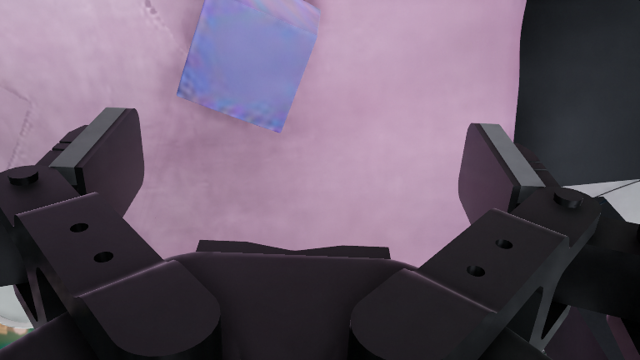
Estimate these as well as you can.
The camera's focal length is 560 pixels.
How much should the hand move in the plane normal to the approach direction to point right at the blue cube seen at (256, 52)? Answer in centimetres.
3.3 centimetres left, then 2.4 centimetres down
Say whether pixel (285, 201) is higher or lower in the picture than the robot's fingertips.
lower
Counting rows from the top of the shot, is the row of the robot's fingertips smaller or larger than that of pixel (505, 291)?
smaller
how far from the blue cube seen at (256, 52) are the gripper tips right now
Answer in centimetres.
18.8 centimetres
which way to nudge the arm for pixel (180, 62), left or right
left
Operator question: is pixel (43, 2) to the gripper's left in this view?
yes
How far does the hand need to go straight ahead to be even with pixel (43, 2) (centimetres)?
25.9 centimetres
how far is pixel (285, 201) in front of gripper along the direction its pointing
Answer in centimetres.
26.1 centimetres
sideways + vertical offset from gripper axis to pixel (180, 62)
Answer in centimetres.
9.8 centimetres left, then 5.2 centimetres down
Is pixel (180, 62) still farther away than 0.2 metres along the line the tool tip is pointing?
yes
